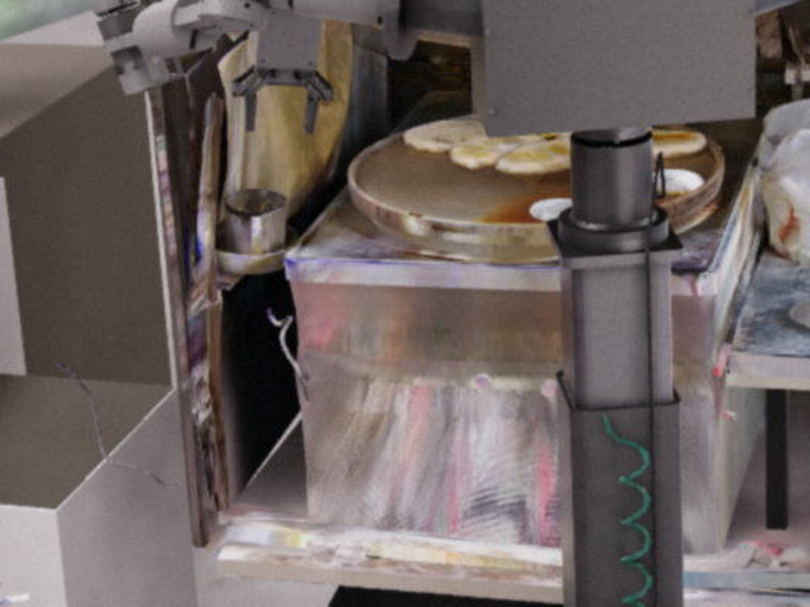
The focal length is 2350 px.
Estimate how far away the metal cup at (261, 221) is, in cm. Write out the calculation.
Actual span: about 8.8 cm
Edge pixels: (226, 221), (284, 221)
Apparent span = 284 - 226 = 58 px
Depth = focal length * actual span / apparent span = 2350 * 8.8 / 58 = 356.6 cm
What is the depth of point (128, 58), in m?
3.162
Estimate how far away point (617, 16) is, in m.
2.741
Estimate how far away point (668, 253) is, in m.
2.849
